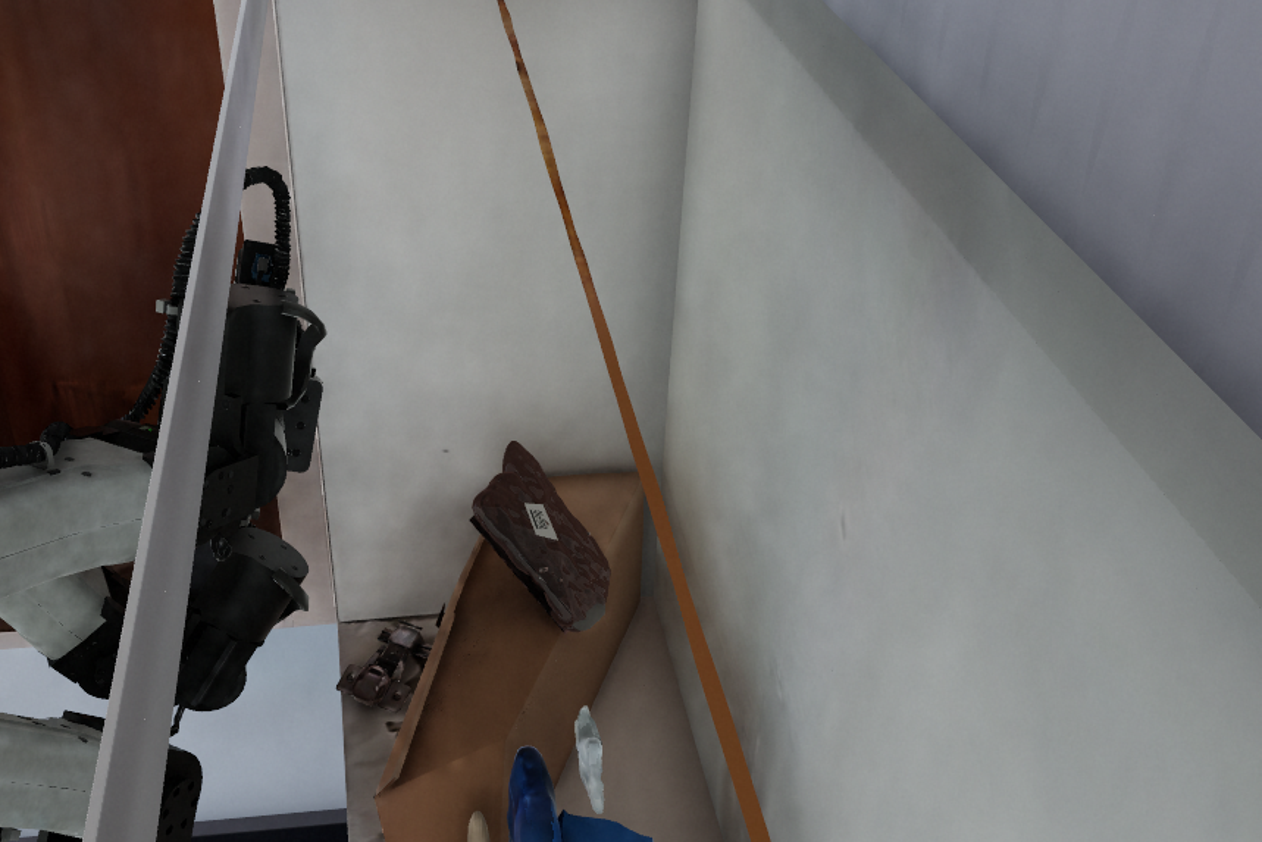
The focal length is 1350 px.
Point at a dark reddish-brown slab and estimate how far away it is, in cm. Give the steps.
Pixel: (519, 512)
Edge pixels: (493, 479), (605, 612)
Span in the image = sqrt((605 - 493)^2 + (612 - 479)^2) = 174 px
Real span ≈ 12.5 cm
Depth = focal length * real span / span in the image = 1350 * 12.5 / 174 = 97.0 cm
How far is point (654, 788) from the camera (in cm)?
101.7
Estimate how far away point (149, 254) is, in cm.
128.1
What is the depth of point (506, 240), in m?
0.99
